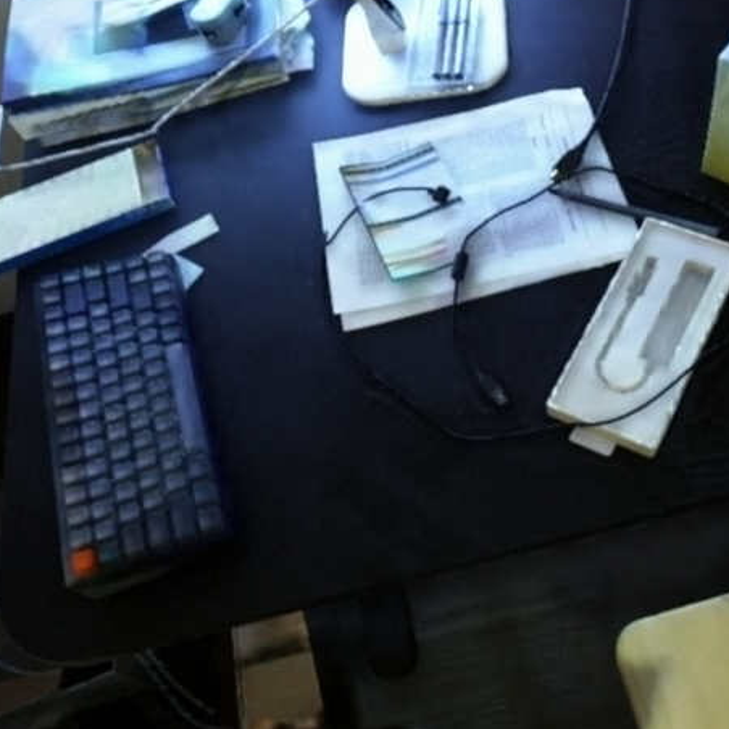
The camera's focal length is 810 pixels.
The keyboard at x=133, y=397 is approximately 0.132 m in width.
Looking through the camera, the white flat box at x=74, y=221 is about 0.825 m away.
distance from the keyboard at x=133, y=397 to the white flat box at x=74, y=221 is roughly 0.254 m
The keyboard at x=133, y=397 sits 0.690 m from the camera.
